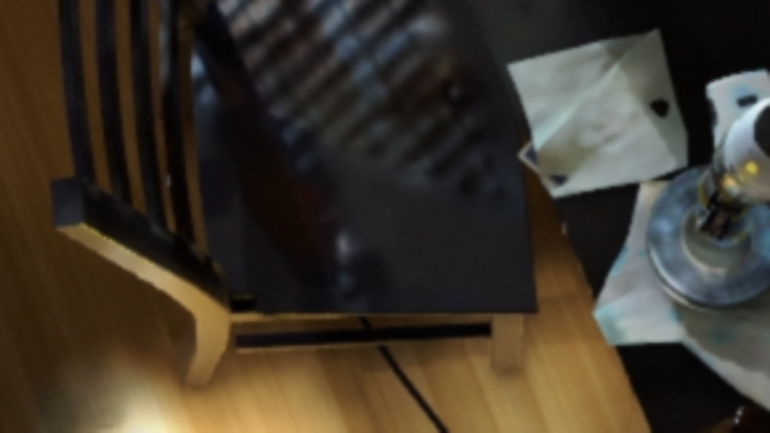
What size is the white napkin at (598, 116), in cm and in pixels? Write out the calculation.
Physical size ≈ 16.3 cm
Endpoints: (531, 134), (674, 96)
Apparent size = sqrt((674 - 531)^2 + (134 - 96)^2) = 148 px
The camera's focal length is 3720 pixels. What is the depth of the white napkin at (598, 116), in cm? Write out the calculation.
Distance = focal length * physical size / apparent size = 3720 * 16.3 / 148 = 409.7 cm
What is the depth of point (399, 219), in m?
4.34
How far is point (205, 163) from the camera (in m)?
4.36
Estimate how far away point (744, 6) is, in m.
4.10
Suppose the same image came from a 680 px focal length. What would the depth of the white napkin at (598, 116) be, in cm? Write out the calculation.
Distance = focal length * physical size / apparent size = 680 * 16.3 / 148 = 74.9 cm
